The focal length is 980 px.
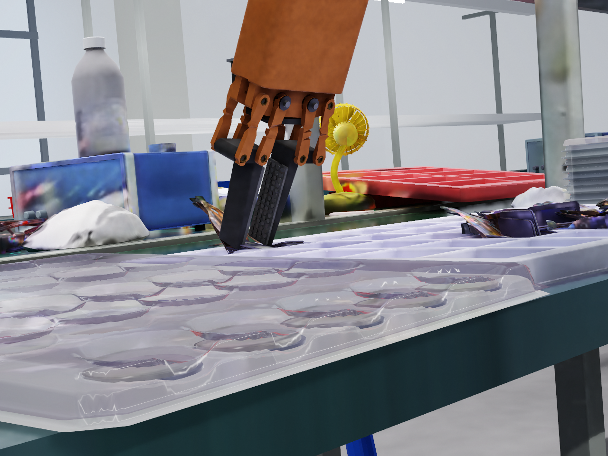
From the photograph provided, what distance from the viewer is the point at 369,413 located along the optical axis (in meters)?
0.35

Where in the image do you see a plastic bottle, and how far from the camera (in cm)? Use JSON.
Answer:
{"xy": [104, 102], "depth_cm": 138.4}

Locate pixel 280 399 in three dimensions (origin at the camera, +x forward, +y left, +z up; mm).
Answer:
(322, 8, -56)

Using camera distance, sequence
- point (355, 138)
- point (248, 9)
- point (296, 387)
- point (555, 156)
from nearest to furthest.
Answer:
point (296, 387), point (248, 9), point (555, 156), point (355, 138)

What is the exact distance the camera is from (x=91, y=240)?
1.19 metres

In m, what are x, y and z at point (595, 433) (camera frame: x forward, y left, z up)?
(1.152, -0.343, -0.242)

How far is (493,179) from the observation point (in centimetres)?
166.2

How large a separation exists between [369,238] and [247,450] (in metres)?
0.46

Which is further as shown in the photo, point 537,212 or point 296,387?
point 537,212

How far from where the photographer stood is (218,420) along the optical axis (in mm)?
303

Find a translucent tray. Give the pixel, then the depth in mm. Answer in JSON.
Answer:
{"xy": [185, 310], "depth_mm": 365}

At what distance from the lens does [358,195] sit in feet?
5.27

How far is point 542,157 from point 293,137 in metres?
1.74

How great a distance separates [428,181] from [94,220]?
0.67m

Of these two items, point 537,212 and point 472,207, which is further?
point 472,207

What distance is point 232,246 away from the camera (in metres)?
0.72

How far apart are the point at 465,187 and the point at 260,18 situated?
2.962 ft

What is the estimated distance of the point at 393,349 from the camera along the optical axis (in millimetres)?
366

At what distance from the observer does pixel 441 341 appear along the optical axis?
387 millimetres
